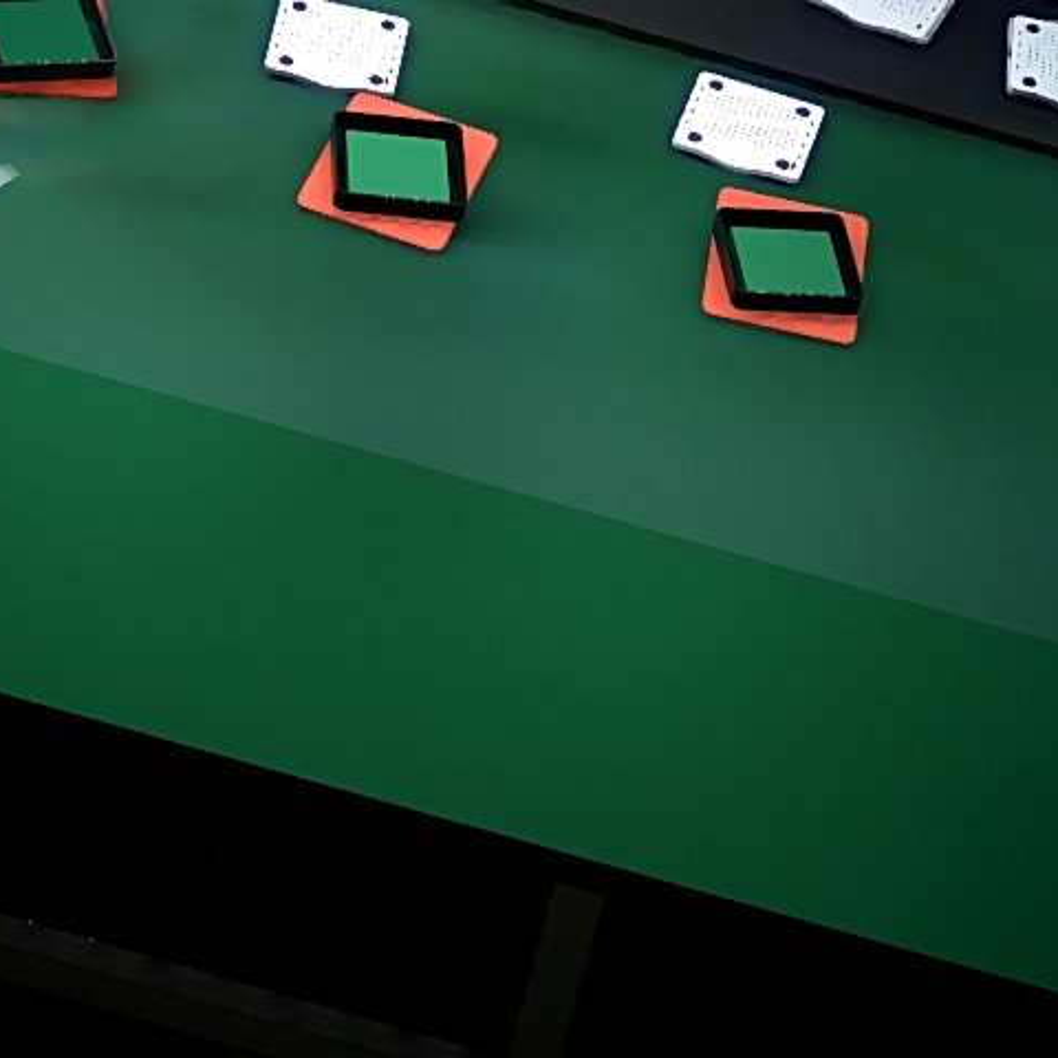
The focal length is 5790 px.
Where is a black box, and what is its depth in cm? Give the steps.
Position in the image: (827, 281)
Endpoints: (718, 257), (857, 264)
Size in pixels = √((857 - 718)² + (264 - 257)²) = 139 px
Actual size ≈ 11.0 cm
Distance from the camera = focal length · actual size / size in pixels = 5790 · 11.0 / 139 = 458.2 cm
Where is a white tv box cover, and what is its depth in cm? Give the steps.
Position in the image: (757, 128)
Endpoints: (685, 110), (810, 149)
Size in pixels = √((810 - 685)² + (149 - 110)²) = 131 px
Actual size ≈ 10.4 cm
Distance from the camera = focal length · actual size / size in pixels = 5790 · 10.4 / 131 = 459.7 cm
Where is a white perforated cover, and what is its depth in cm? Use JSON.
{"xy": [1056, 65], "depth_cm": 471.2}
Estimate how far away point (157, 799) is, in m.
4.992
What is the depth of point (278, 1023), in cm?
457.4
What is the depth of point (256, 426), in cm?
424.9
